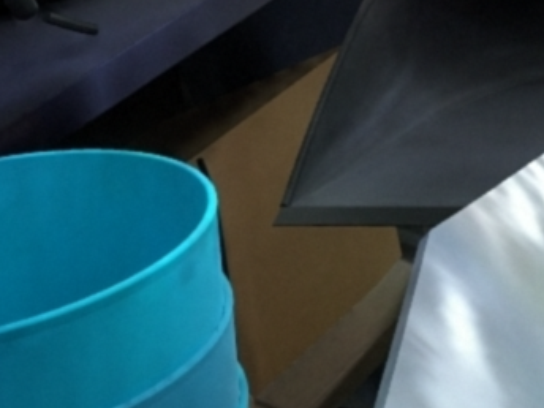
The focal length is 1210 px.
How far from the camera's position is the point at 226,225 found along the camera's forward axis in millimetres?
1026

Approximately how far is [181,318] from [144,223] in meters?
0.049

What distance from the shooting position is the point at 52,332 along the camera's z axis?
0.157 meters

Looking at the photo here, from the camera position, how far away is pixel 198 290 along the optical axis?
177mm

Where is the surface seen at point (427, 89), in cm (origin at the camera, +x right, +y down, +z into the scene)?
(7.0, -5.1, 54.2)

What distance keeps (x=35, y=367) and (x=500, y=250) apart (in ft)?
0.264

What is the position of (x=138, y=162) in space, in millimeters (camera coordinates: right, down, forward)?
(-24, -7, 215)

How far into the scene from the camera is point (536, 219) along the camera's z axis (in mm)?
110

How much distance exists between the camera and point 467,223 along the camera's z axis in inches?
3.78

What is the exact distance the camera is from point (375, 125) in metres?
0.504

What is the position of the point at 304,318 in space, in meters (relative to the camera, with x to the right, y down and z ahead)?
(0.031, 0.109, 1.145)

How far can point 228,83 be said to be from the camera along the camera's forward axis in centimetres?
151.7

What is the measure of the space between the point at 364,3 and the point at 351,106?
0.043 metres

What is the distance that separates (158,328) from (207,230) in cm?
1.8

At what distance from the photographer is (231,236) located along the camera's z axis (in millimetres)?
1033

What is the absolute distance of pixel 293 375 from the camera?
43.66 inches
